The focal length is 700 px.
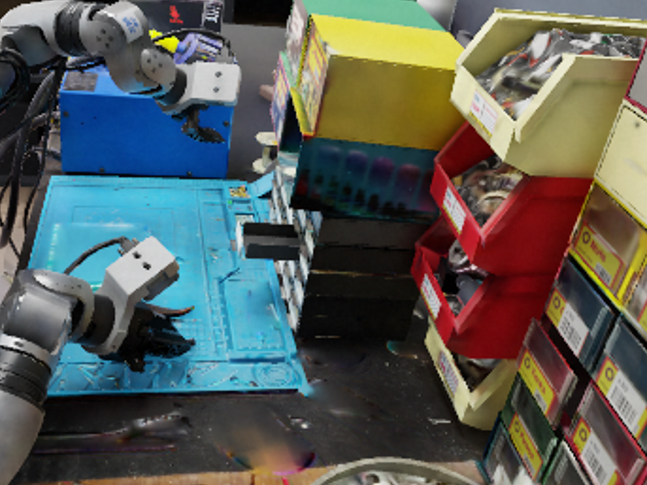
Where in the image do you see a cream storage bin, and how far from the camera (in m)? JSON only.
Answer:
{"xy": [561, 129], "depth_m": 0.539}

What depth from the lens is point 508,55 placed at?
0.61 m

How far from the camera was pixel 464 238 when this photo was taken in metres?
0.61

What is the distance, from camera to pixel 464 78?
603 millimetres

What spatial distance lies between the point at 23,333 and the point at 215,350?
25.4 centimetres

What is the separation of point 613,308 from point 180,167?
675mm

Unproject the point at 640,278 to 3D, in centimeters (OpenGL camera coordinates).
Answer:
(20.8, -2.3, -48.1)

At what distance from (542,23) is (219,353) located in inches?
17.80

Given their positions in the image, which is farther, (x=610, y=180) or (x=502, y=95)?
(x=502, y=95)

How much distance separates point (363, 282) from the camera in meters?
0.76

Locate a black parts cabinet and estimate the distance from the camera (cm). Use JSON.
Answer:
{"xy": [344, 284], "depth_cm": 75.7}

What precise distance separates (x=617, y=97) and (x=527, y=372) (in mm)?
232

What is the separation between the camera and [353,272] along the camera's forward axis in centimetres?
75.4

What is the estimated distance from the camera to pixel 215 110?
3.378 ft

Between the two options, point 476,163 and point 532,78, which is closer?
point 532,78

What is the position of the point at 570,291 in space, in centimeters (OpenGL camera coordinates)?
(18.8, -3.7, -55.6)

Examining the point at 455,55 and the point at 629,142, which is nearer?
the point at 629,142

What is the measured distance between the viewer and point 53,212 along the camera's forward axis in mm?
944

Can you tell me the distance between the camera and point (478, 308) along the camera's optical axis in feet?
2.04
